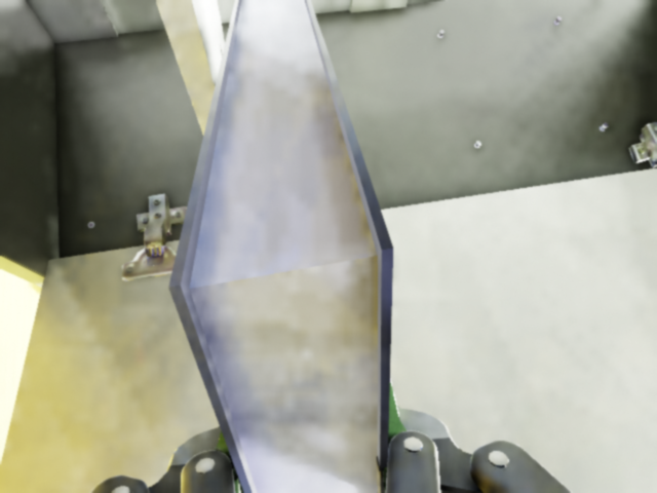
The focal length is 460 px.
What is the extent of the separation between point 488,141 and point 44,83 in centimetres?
49.9

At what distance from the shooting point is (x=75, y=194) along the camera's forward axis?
1.609 feet

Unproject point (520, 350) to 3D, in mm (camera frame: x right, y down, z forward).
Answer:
(158, 85, 381)

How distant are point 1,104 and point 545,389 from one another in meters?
0.516

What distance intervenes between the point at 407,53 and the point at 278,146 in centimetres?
52.3

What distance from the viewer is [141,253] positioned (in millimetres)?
448

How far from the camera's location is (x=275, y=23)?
19.9 centimetres

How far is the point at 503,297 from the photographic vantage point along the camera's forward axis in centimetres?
41.4

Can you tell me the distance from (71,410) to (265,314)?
0.347 meters

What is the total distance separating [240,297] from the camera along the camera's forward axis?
7.9 centimetres

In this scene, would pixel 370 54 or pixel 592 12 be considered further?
pixel 592 12

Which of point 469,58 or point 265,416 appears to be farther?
point 469,58

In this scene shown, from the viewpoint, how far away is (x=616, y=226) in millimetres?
465

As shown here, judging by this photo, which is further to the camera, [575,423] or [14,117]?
[14,117]

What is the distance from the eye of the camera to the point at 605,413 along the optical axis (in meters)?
0.348

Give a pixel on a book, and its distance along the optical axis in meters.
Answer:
(279, 312), 0.082 meters

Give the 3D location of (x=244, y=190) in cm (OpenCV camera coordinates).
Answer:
(-1.8, -1.2, 9.8)

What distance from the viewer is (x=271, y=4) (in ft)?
0.743
